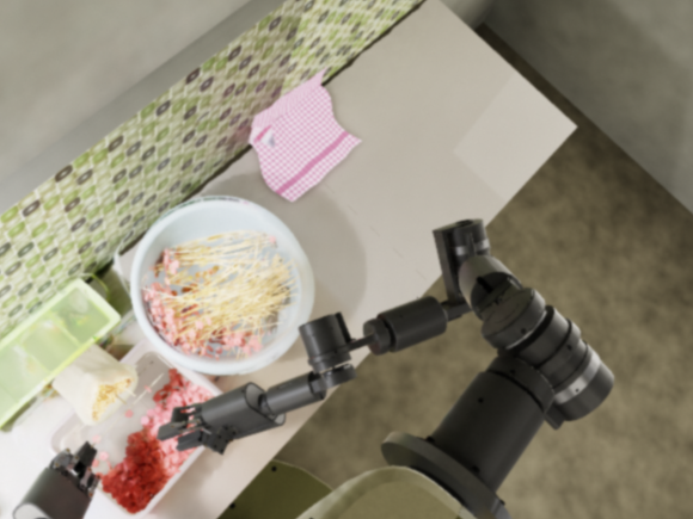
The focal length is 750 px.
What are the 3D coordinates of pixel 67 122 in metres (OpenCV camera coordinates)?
(-0.388, -0.191, 1.056)

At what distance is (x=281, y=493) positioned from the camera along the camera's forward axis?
6.076 ft

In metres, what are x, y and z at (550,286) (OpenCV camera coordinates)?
(0.710, 0.096, 2.615)

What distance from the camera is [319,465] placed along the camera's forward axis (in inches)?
88.40

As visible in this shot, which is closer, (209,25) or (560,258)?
(209,25)

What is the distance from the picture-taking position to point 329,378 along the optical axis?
3.580ft

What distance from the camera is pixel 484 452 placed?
80.2 cm

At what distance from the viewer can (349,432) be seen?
2297 mm

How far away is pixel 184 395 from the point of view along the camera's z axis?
1.458m

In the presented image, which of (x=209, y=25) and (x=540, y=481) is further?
(x=540, y=481)

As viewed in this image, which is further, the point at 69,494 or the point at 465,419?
the point at 69,494

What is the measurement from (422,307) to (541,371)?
320 mm

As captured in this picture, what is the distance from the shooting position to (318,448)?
7.419 ft

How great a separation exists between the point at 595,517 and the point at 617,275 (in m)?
0.844

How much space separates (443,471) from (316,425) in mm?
1560

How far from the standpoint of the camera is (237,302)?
1467mm

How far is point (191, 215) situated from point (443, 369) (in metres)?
1.199
